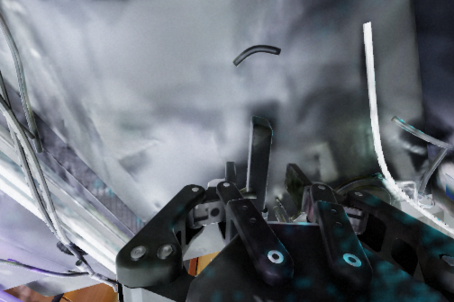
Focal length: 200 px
* **pre-approach end effector alignment for the black bar located at (x=260, y=178):** 0.2 inches to the right, 0.6 inches down
* **forward gap from the jaw tips along the tool axis to the black bar located at (x=260, y=178):** 0.7 inches
* **sideways alignment to the surface at (x=46, y=140):** 7.8 inches to the left
* **the surface at (x=367, y=116) horizontal side vs hand:** right
* **the surface at (x=46, y=140) vertical displacement from gripper boresight, wrist camera:** 0.8 inches up
* **gripper line to the surface at (x=367, y=116), vertical (wrist cam):** 1.7 inches up
